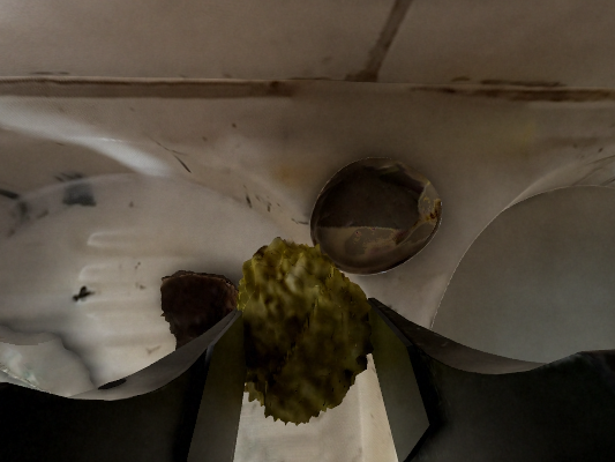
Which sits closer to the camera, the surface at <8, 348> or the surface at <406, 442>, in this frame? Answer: Should be the surface at <406, 442>.
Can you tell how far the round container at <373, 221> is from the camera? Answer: It's 0.224 m away.
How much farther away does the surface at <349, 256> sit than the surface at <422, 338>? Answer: Estimated 0.138 m.
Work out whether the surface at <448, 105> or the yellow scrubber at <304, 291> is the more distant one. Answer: It would be the surface at <448, 105>.
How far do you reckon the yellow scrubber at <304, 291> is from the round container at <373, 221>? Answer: 0.117 m
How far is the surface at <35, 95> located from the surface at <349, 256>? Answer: About 0.233 m apart.
